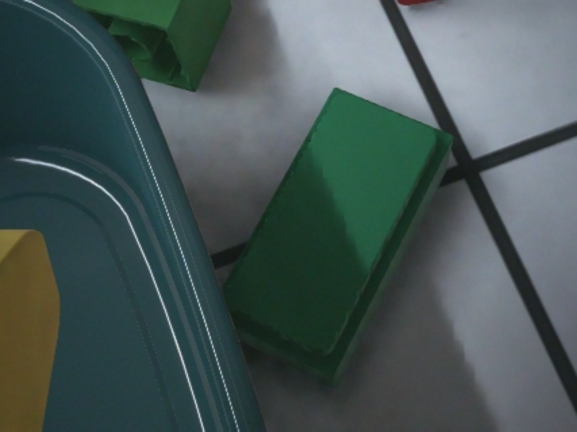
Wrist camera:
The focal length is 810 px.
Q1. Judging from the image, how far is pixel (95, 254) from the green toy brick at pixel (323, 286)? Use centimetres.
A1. 6.4 cm

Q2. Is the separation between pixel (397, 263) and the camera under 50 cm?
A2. yep

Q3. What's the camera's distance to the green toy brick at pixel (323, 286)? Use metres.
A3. 0.177 m

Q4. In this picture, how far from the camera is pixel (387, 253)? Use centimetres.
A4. 18.3 cm

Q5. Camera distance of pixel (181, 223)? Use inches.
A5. 5.5 in

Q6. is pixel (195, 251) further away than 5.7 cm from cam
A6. yep

